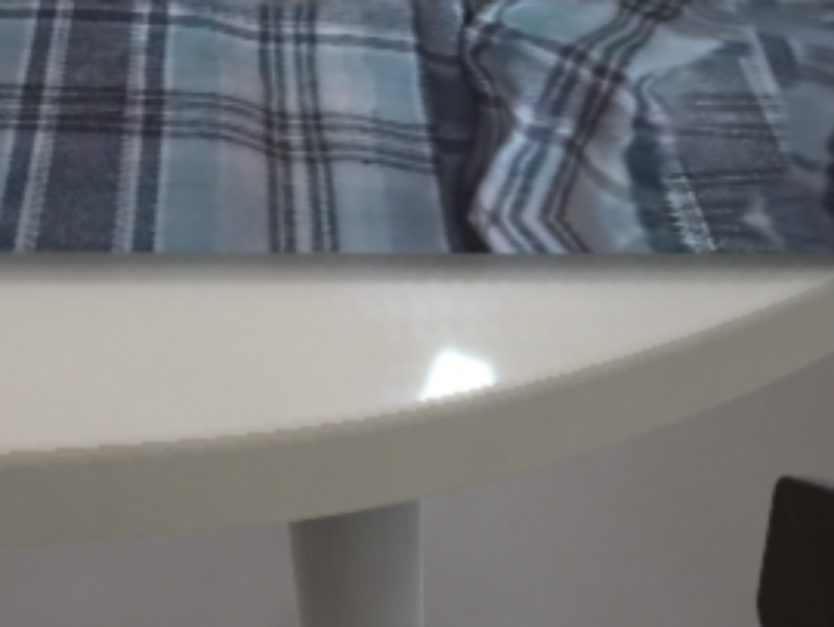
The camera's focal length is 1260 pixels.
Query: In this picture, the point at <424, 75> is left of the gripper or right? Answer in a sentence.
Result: To line up with the point at <424, 75>, the gripper must shift right.
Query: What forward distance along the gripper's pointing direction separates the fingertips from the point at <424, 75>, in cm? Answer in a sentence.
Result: The approach depth from the fingertips to the point at <424, 75> is about 22.9 centimeters.
